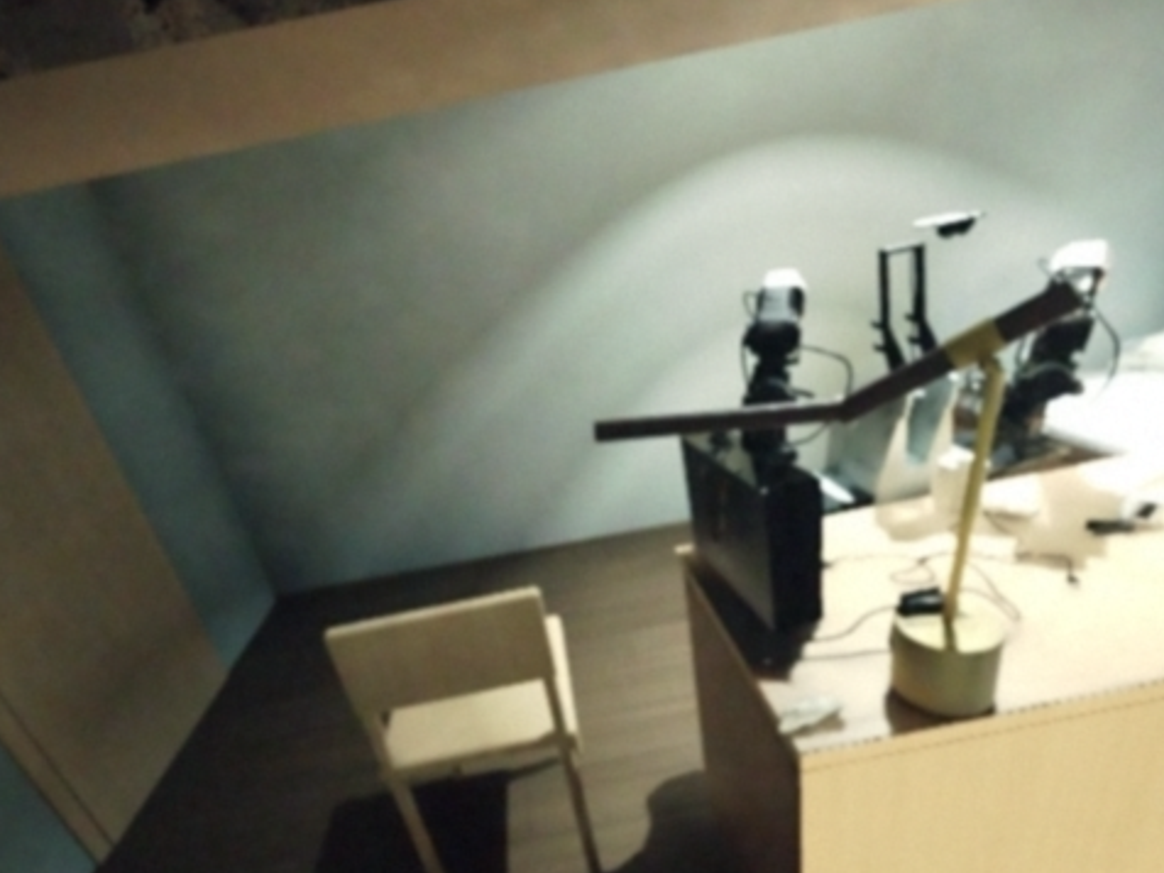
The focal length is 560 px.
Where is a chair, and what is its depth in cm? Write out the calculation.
Location: (431, 678)
Endpoints: (379, 773), (576, 732)
Size in the image = sqrt((576 - 379)^2 + (773 - 732)^2) = 201 px
True size ≈ 41.3 cm
Depth = focal length * true size / size in the image = 560 * 41.3 / 201 = 115.1 cm
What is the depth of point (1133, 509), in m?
0.965
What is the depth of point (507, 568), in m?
2.809
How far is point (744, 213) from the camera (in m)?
2.319
